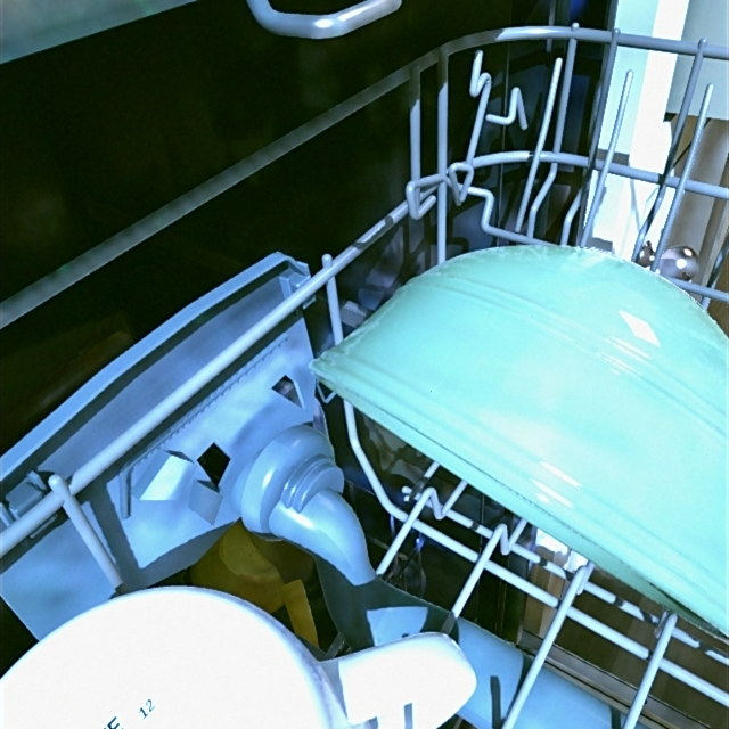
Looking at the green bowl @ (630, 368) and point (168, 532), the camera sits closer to the green bowl @ (630, 368).
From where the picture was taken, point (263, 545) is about 58 cm away.
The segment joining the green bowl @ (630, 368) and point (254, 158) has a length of 12 cm.
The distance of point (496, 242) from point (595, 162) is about 9 cm.
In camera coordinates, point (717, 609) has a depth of 14 cm.
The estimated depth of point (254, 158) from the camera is 18 cm.
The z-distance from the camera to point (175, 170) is 50 cm.
